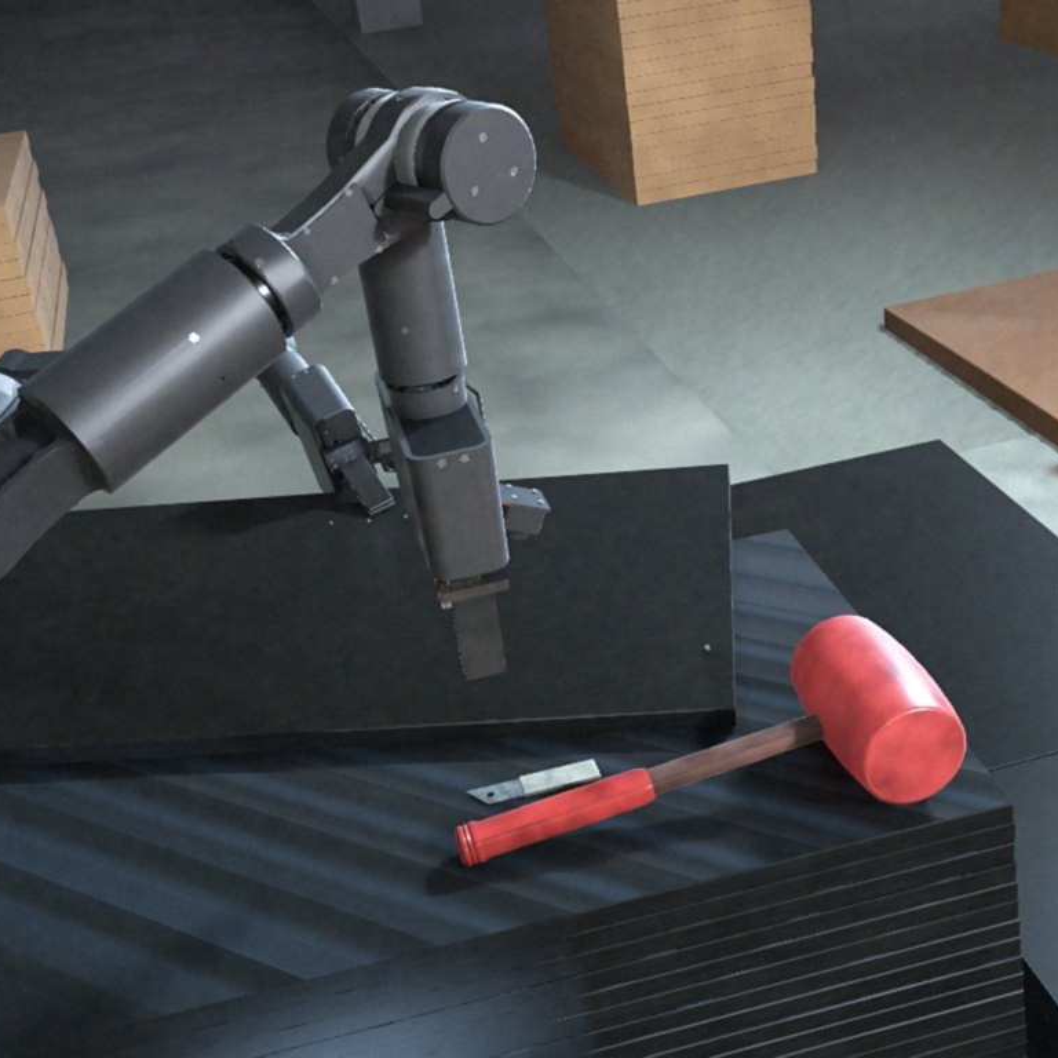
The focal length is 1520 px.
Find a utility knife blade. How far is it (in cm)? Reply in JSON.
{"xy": [529, 784], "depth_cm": 96.5}
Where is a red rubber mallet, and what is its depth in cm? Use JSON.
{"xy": [867, 714], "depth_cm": 88.7}
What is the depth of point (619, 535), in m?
1.237
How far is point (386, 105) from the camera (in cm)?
72.9
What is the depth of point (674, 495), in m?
1.295
